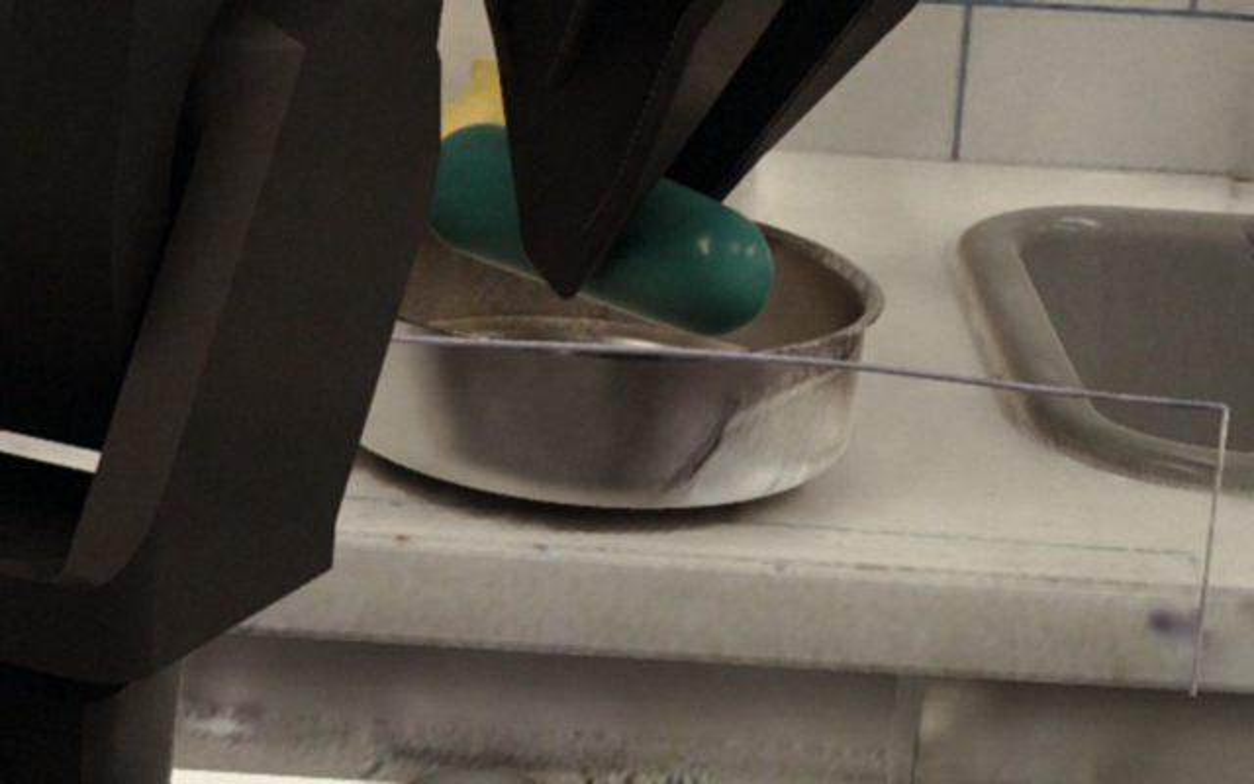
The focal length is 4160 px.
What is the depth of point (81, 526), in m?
0.362
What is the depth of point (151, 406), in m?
0.363
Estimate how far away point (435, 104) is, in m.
0.397
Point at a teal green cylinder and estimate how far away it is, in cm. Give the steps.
Location: (673, 234)
Edges: (658, 325), (716, 200)
Apparent span = √((716 - 658)² + (325 - 200)²) = 138 px
Actual span ≈ 2.3 cm
Distance = focal length × actual span / apparent span = 4160 × 2.3 / 138 = 69.3 cm
